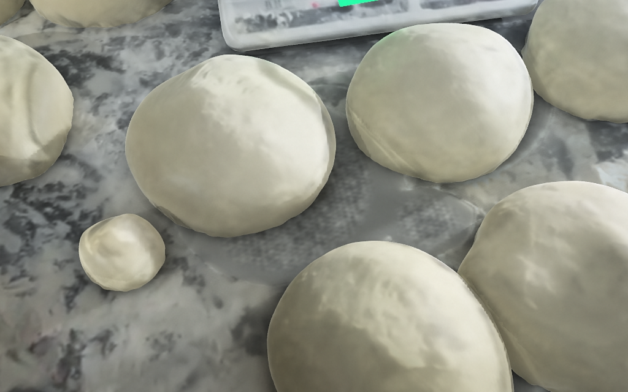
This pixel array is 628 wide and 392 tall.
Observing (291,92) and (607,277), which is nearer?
(607,277)

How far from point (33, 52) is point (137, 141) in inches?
6.12

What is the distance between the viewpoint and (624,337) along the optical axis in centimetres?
31.7

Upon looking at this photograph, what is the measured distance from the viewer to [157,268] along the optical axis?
15.47 inches

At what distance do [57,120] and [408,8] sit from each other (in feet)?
1.149

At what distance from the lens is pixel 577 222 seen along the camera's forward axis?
35.9 centimetres

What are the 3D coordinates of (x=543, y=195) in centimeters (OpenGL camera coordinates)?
(17.3, 0.1, -38.3)

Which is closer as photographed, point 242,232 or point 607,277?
point 607,277

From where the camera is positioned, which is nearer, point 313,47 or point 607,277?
point 607,277

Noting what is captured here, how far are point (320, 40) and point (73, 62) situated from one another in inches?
9.87

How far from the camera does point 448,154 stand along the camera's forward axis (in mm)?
415

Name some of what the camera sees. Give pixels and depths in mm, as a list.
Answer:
- small pale dough ball (122, 267): 372 mm

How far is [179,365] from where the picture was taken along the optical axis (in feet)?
1.185

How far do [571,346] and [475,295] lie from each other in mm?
65

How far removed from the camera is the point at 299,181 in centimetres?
39.5

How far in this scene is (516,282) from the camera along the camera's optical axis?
33.9 cm

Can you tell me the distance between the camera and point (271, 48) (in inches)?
20.75

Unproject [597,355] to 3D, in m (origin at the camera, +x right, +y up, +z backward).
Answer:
(0.178, -0.100, -0.319)
